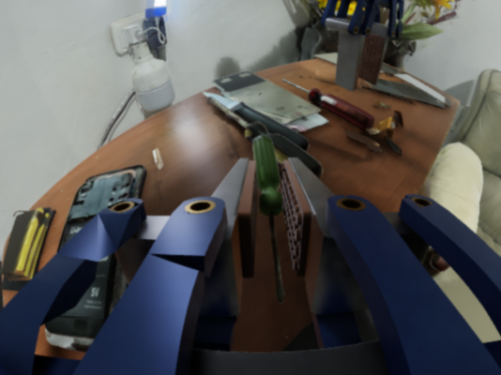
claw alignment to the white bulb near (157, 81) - Left 18.1 centimetres, then up 9.1 centimetres.
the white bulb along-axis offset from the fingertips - 27.8 centimetres.
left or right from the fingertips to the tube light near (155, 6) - Left.
